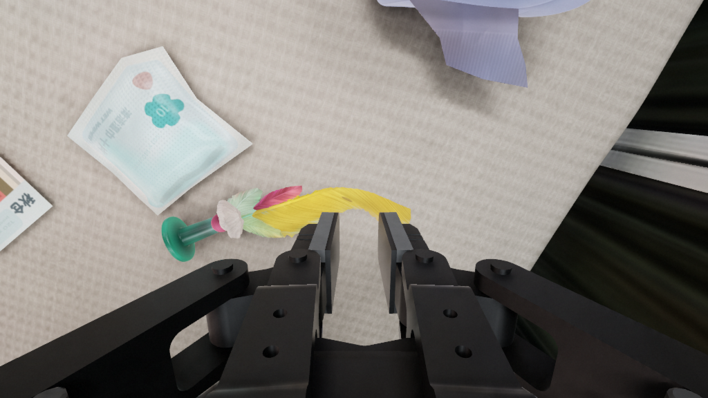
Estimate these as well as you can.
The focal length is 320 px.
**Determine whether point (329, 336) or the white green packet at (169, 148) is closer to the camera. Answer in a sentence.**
Point (329, 336) and the white green packet at (169, 148) differ in depth, and the closer of them is the white green packet at (169, 148).

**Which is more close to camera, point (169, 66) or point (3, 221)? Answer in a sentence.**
Between point (3, 221) and point (169, 66), the nearer to the camera turns out to be point (169, 66).

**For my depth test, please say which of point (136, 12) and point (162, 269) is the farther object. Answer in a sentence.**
Checking point (136, 12) against point (162, 269), the farther from the camera turns out to be point (162, 269).

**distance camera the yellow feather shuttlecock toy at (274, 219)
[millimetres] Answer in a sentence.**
The yellow feather shuttlecock toy at (274, 219) is at a depth of 250 millimeters.

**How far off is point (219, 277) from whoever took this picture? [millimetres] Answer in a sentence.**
Point (219, 277) is at a depth of 77 millimeters.

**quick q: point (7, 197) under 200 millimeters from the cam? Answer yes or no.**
no

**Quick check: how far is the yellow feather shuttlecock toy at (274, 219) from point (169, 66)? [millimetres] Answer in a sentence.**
Between the yellow feather shuttlecock toy at (274, 219) and point (169, 66), the distance is 130 millimeters.

